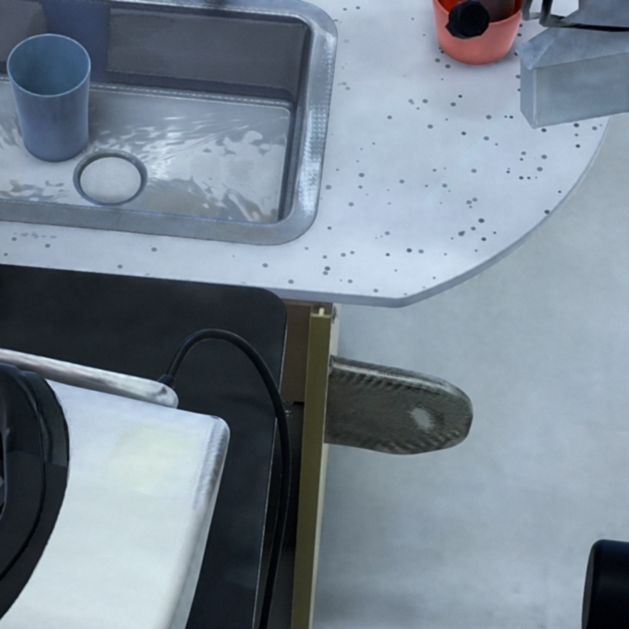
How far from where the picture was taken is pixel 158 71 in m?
1.524

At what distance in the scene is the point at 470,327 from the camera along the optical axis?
2054 mm

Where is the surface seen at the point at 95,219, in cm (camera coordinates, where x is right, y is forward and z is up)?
(-12.0, 138.7, 5.2)

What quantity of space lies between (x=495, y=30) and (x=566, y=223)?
0.700 m

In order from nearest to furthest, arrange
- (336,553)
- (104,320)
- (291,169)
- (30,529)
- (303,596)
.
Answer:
1. (30,529)
2. (104,320)
3. (291,169)
4. (303,596)
5. (336,553)

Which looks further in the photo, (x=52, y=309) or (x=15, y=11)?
(x=15, y=11)

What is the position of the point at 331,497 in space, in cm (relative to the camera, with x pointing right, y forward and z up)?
(1.3, 195.0, -14.1)

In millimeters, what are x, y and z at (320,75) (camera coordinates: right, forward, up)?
(3, 1457, 138)

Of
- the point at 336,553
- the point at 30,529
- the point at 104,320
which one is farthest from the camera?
the point at 336,553

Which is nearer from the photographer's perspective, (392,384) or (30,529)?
(30,529)

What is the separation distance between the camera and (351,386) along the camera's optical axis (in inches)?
57.63

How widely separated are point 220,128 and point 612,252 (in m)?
0.663

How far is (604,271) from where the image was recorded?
6.868 ft

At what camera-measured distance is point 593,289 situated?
208.2 centimetres

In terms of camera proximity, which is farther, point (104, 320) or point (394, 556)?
point (394, 556)

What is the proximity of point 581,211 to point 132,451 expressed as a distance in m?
1.232

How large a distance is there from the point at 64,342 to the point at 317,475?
1.170ft

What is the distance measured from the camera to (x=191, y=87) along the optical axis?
1.531m

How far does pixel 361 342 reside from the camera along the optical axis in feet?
6.695

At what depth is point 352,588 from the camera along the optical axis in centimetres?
190.2

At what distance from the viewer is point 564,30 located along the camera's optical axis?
1204 millimetres

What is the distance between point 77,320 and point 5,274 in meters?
0.044

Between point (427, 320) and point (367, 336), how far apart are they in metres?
0.052
